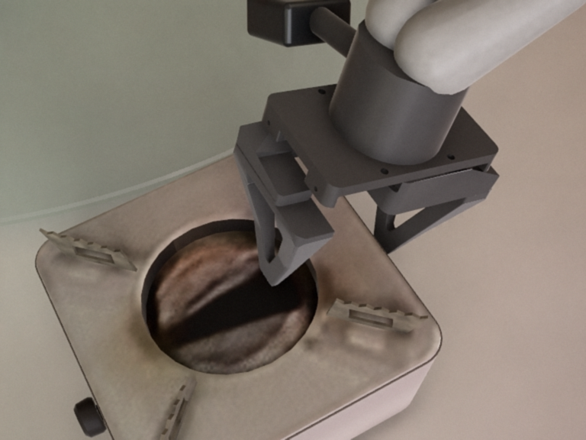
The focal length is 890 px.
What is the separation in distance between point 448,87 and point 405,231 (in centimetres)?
13.3

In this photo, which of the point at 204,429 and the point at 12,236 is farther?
the point at 12,236

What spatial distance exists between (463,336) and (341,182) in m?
0.186

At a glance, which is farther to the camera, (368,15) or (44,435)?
(44,435)

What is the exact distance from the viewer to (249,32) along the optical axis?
47.8 cm

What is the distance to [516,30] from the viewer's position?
0.358 metres

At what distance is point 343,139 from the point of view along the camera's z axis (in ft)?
1.347

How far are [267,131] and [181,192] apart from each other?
103mm

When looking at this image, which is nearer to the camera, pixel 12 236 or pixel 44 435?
pixel 44 435

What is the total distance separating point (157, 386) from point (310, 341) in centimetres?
7.9

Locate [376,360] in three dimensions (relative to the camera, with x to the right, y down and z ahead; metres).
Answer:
(0.042, 0.070, 0.444)

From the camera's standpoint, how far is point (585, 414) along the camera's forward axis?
50.2 cm

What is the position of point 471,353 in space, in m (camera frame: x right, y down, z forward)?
(0.106, 0.079, 0.527)

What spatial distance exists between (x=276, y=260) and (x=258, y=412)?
76 millimetres

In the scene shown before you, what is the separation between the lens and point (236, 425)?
16.87 inches

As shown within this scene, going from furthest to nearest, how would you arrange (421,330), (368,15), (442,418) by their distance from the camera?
1. (442,418)
2. (421,330)
3. (368,15)

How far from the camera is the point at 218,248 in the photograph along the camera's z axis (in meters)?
0.501

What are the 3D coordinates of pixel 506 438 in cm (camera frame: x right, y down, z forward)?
(11.9, 12.2, 49.6)

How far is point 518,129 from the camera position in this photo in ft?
2.039

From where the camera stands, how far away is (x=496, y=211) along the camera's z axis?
0.583 meters

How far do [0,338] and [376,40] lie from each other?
308mm

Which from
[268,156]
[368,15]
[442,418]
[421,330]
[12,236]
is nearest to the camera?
[368,15]

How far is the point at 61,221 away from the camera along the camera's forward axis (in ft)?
1.957
